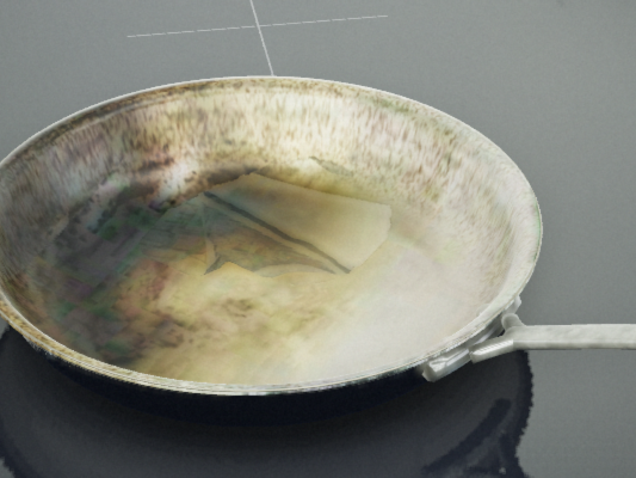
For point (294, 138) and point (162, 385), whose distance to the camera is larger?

point (294, 138)

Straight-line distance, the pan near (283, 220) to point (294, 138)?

4.0 cm

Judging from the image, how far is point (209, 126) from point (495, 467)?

21.4 cm

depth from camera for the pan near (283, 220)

92.2 cm

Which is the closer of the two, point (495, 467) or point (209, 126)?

point (495, 467)

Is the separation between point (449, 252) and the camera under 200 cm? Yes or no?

yes

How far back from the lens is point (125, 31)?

105.5 cm

